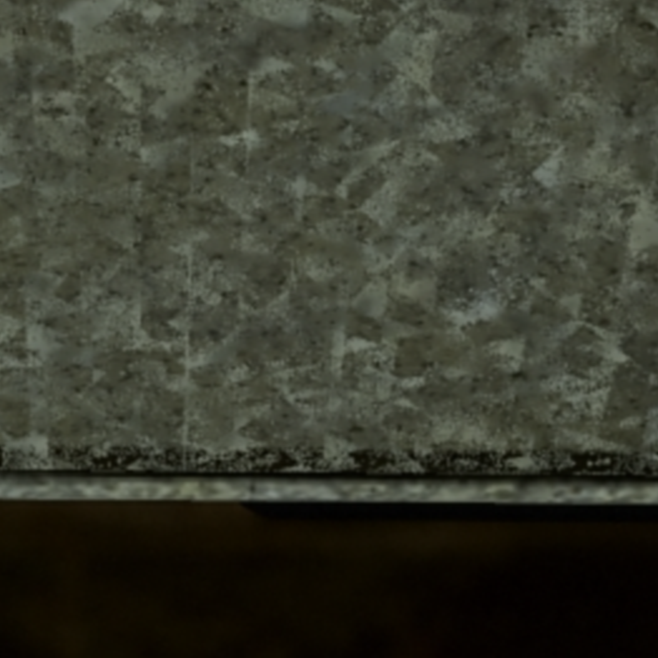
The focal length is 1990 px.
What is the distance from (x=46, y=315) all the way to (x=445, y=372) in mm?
242

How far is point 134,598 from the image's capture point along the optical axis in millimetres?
1473

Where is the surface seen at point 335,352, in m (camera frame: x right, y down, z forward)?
(0.004, 0.014, 1.188)

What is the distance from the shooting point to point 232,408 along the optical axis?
1249mm

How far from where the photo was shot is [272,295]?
1.179m

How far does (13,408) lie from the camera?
1.241 metres

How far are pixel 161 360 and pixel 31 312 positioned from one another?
0.087m

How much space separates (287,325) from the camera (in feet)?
3.931

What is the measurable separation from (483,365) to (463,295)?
2.50 inches

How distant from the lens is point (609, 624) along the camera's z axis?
1.484m

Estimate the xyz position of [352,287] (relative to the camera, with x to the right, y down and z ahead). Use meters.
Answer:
(0.014, -0.025, 1.178)

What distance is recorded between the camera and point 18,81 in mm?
1056

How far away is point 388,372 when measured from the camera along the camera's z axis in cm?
120.3

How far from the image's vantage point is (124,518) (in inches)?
59.97

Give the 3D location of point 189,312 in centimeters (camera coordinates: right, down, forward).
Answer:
(-8.3, -1.0, 118.7)

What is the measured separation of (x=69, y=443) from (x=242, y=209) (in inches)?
9.61
